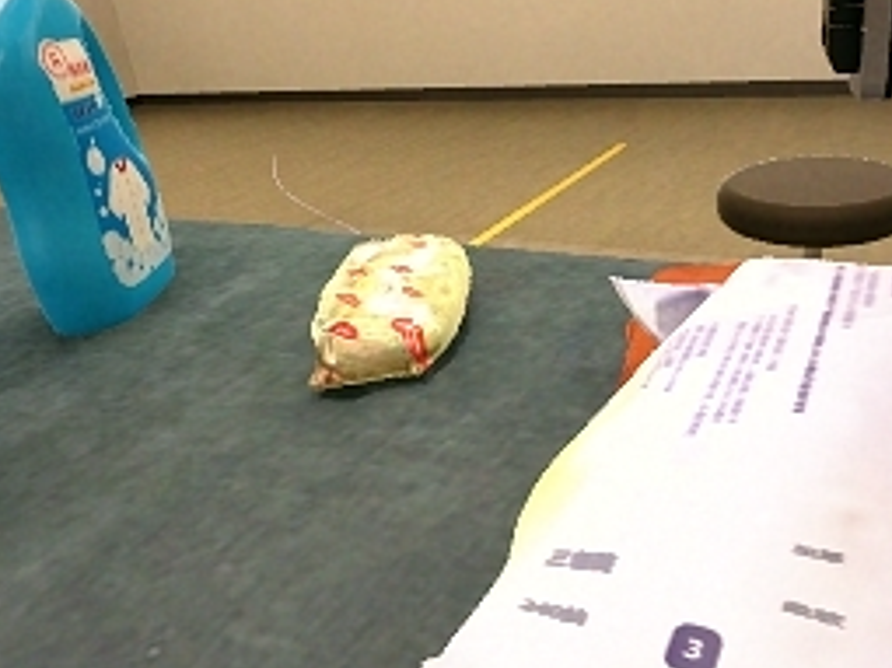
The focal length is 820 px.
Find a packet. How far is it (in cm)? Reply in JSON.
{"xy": [421, 302], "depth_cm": 43.8}
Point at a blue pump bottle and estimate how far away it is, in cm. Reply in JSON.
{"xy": [96, 180], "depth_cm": 51.6}
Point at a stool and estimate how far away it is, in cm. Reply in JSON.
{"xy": [813, 211], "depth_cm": 128.4}
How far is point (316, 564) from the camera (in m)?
0.307
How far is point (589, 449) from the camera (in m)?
0.192
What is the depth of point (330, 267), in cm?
59.2
